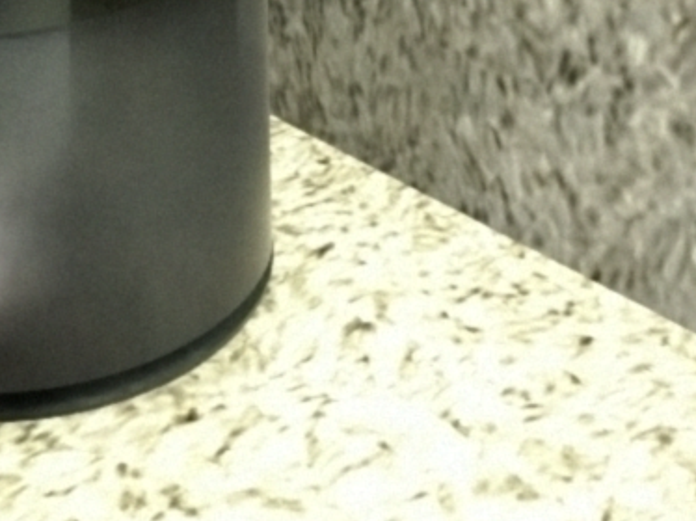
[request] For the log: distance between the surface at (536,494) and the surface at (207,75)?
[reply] roughly 0.177 metres
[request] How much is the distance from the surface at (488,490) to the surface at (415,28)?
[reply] Just about 0.228 metres.
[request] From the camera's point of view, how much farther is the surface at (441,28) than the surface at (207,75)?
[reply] The surface at (441,28) is farther by 0.120 metres.
